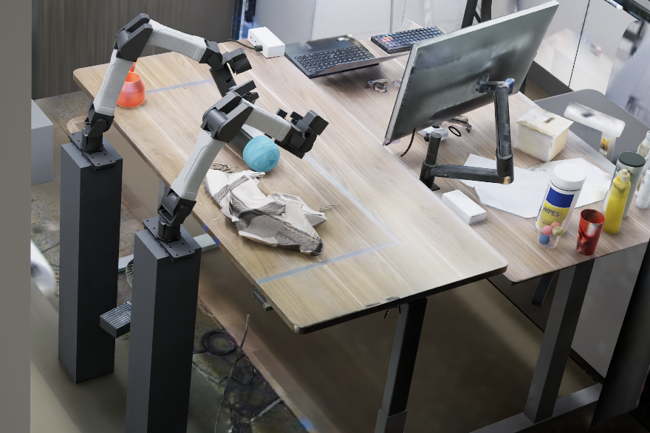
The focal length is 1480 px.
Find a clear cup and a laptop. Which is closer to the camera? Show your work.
Clear cup: pixel (549, 224), depth ≈ 448.1 cm
Laptop: pixel (324, 61), depth ≈ 528.3 cm
Compare the depths: 448.1 < 528.3
Answer: clear cup
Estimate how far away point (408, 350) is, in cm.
431.2
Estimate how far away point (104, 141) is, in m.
4.574
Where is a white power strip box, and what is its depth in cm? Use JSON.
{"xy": [258, 35], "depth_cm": 516.9}
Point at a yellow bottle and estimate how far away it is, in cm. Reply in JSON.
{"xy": [614, 201], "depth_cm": 459.9}
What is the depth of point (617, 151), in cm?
533.8
